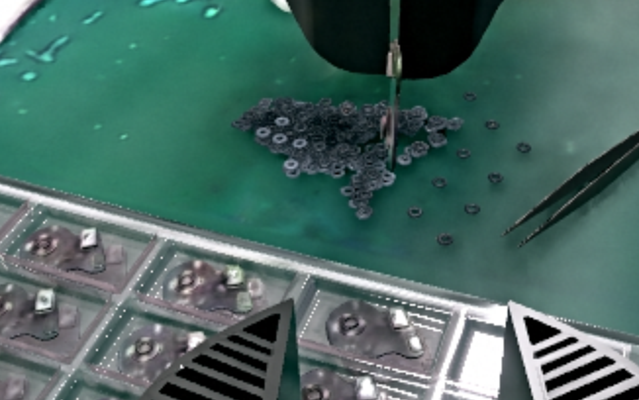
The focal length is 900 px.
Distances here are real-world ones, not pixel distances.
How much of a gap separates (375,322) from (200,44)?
177 millimetres

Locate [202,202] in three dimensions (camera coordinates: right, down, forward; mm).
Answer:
(-40, 1, 314)

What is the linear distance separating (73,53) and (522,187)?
19.8 centimetres

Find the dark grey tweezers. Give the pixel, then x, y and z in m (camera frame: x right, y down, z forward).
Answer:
[636, 150], at (0.113, -0.018, 0.317)

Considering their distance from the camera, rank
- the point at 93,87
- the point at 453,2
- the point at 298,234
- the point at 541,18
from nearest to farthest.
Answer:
1. the point at 453,2
2. the point at 298,234
3. the point at 93,87
4. the point at 541,18

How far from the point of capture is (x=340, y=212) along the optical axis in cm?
30.9

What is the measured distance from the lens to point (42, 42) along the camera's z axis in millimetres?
394

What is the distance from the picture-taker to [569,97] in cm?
35.6

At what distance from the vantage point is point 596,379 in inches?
4.26

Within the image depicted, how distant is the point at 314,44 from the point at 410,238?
133 mm

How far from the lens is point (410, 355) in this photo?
0.254m

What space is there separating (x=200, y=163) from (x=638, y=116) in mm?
169

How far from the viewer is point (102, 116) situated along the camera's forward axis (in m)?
0.353

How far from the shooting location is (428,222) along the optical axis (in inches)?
11.97

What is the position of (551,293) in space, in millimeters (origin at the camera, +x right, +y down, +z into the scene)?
(72, 29, 279)

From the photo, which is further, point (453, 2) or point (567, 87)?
point (567, 87)

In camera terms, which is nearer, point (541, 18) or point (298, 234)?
point (298, 234)

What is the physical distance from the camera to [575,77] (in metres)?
0.366
